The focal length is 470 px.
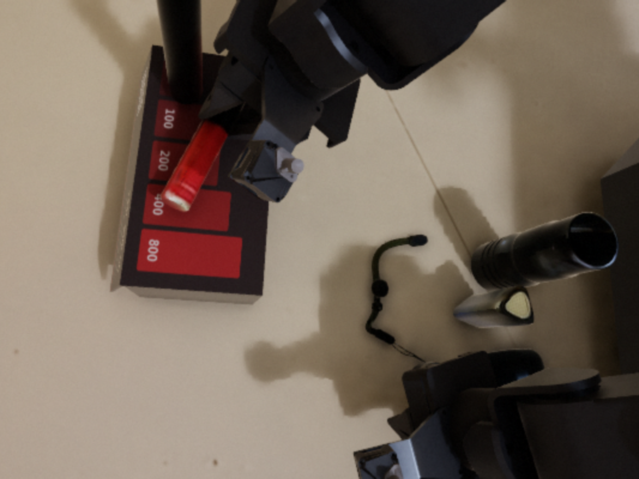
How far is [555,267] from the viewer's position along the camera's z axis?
41.2 centimetres

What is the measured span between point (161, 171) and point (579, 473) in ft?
1.120

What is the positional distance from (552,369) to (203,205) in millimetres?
277

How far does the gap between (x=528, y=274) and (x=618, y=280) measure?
4.78 inches

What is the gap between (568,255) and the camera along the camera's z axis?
39.1 centimetres

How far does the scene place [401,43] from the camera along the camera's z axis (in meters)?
0.245

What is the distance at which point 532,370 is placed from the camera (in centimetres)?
49.2

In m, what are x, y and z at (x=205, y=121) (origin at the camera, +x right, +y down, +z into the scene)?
(-0.086, -0.089, 0.352)

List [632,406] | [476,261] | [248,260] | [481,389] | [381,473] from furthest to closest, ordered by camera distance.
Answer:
[476,261], [248,260], [481,389], [381,473], [632,406]

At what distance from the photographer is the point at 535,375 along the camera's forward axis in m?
0.309

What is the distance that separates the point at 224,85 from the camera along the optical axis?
286 mm

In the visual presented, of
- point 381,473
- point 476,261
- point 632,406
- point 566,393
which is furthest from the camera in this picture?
point 476,261

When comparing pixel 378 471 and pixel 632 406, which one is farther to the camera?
pixel 378 471

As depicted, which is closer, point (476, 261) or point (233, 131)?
point (233, 131)

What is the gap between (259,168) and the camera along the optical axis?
0.241 metres

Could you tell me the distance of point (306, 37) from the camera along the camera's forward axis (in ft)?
0.818

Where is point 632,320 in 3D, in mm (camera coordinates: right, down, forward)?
(302, 78, 473)

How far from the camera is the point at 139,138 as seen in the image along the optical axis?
1.239 feet

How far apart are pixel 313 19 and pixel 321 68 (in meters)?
0.026

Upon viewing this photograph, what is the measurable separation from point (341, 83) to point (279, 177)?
6.6cm

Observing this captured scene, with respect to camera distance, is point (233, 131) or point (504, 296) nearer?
point (233, 131)

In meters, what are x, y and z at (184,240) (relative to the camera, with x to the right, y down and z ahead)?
(-0.108, 0.000, 0.367)

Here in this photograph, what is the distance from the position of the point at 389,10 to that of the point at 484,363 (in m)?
0.268
